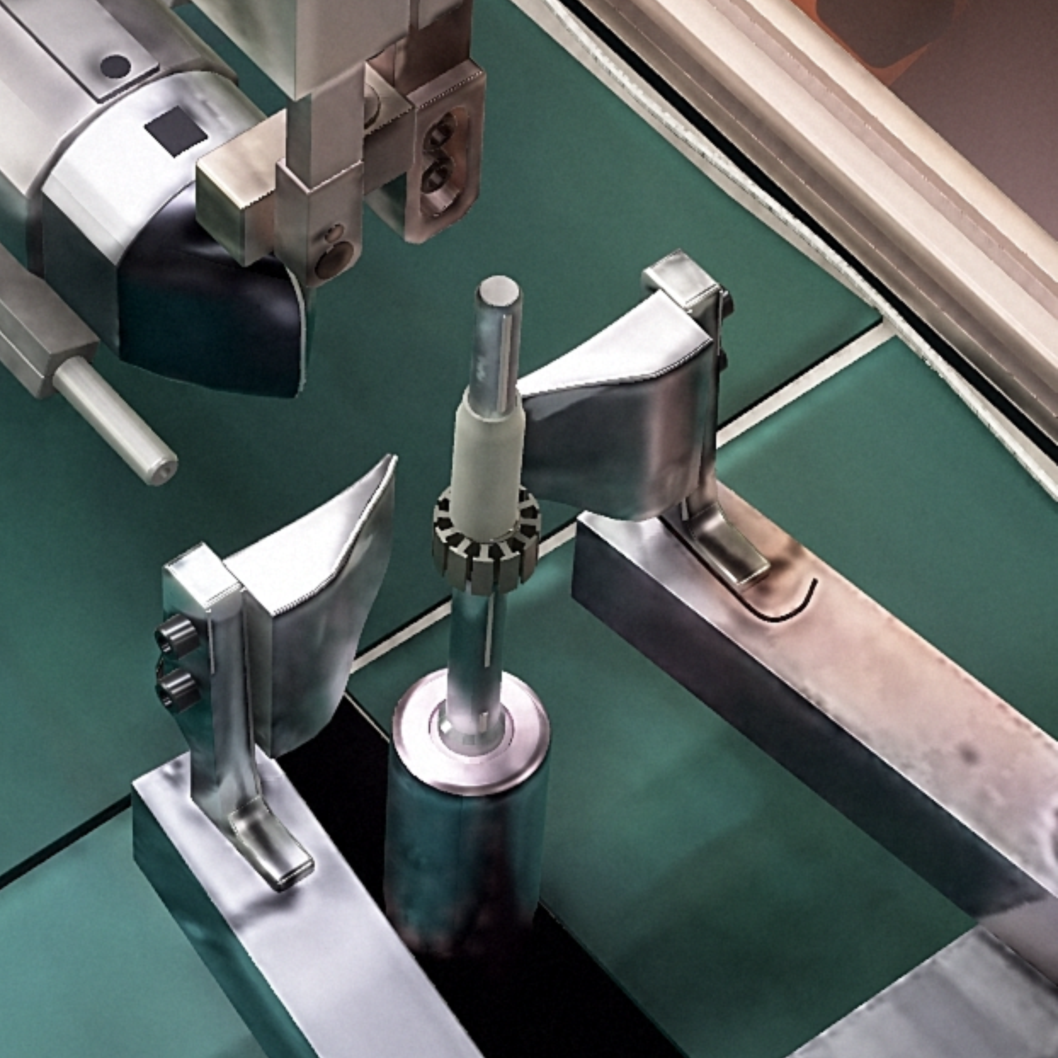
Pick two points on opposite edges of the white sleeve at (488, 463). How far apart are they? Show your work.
True span: about 1.1 cm
Edge pixels: (452, 460), (521, 466)
Span in the image = sqrt((521 - 452)^2 + (466 - 460)^2) = 69 px
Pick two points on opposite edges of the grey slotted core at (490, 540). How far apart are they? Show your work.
True span: about 1.7 cm
Edge pixels: (432, 540), (539, 540)
Span in the image = 539 - 432 = 107 px
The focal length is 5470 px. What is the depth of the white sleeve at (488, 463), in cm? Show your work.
Depth = focal length * true span / span in the image = 5470 * 1.1 / 69 = 87.2 cm
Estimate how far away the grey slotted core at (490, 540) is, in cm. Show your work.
Depth = focal length * true span / span in the image = 5470 * 1.7 / 107 = 86.9 cm
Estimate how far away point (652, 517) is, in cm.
91.8
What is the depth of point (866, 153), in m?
1.057
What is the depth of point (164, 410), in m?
1.045
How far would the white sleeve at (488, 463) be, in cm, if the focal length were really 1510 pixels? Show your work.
Depth = focal length * true span / span in the image = 1510 * 1.1 / 69 = 24.1 cm
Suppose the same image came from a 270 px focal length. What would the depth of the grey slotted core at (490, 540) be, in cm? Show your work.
Depth = focal length * true span / span in the image = 270 * 1.7 / 107 = 4.3 cm
